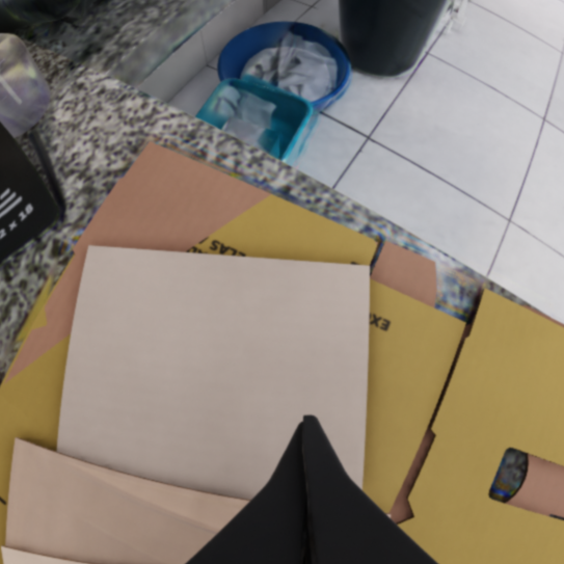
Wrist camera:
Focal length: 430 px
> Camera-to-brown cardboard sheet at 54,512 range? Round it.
18 cm
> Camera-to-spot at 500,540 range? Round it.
18 cm
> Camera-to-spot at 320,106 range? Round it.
108 cm
